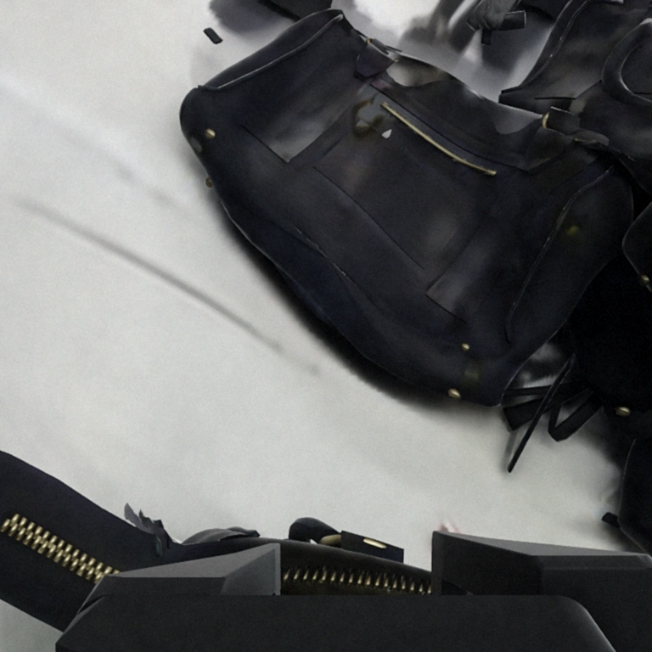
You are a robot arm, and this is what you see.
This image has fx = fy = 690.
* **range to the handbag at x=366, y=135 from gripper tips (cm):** 41.9
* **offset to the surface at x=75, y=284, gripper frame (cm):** 18.4 left; 4.8 up; 31.8 forward
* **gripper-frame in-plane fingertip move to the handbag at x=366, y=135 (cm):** 2.4 right; 16.0 up
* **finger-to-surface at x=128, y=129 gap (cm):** 44.1
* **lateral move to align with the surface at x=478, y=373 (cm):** 9.2 right
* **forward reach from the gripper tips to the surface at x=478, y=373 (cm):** 27.6
